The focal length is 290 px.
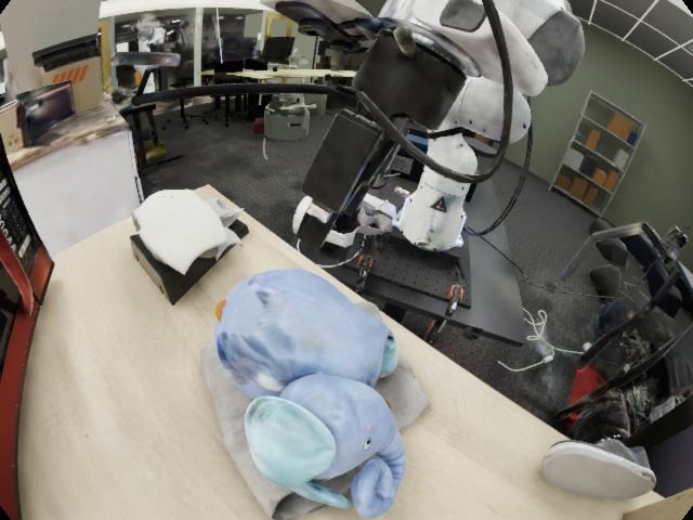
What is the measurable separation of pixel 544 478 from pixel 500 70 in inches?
16.86

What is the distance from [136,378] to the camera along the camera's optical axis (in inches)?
10.65

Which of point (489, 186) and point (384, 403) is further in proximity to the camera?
point (489, 186)

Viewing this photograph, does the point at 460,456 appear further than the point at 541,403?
No

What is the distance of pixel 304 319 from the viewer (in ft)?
0.723

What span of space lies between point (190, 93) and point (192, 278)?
497mm

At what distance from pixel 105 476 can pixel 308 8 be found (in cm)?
45.0

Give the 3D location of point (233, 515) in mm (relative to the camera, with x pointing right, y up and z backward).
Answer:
(-108, -243, -189)

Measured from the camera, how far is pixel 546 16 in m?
0.152

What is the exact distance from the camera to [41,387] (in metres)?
0.207

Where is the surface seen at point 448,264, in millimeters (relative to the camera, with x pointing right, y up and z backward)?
(256, -12, -703)

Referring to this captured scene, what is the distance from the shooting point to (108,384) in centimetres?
25.2

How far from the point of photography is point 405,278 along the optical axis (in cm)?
63.9

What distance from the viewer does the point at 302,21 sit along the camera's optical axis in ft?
0.500

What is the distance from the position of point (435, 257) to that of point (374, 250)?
0.483 ft

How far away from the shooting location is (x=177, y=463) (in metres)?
0.214

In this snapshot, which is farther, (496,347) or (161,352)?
(496,347)
